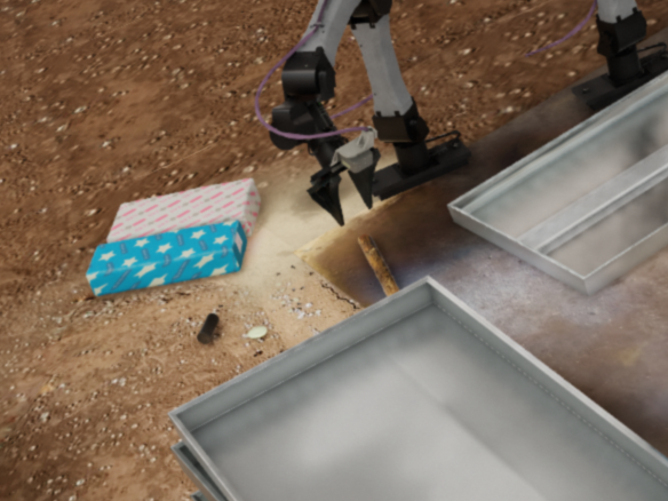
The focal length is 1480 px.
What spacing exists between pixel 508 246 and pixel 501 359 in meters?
0.78

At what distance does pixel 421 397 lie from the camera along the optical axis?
5.898 ft

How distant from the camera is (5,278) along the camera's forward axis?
3.05 meters

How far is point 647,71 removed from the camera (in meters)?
2.92

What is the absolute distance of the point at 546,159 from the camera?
278.8 cm

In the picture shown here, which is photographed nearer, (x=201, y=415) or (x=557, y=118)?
(x=201, y=415)

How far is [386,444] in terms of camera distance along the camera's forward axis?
174.1 centimetres

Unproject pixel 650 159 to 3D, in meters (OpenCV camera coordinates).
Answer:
(0.574, -0.165, 2.686)

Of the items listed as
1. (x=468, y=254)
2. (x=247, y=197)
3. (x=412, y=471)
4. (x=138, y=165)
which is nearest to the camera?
(x=412, y=471)

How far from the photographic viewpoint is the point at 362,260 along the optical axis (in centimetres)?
270.8

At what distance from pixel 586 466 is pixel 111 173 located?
1921 millimetres

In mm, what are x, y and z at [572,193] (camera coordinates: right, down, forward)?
(433, -103, 2686)

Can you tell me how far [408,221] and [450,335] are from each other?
898mm

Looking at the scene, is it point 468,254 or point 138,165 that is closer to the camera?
point 468,254

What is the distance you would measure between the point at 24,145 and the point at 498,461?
219.1 cm

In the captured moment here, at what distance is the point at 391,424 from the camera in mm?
1768

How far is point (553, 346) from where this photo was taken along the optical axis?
2.34 meters
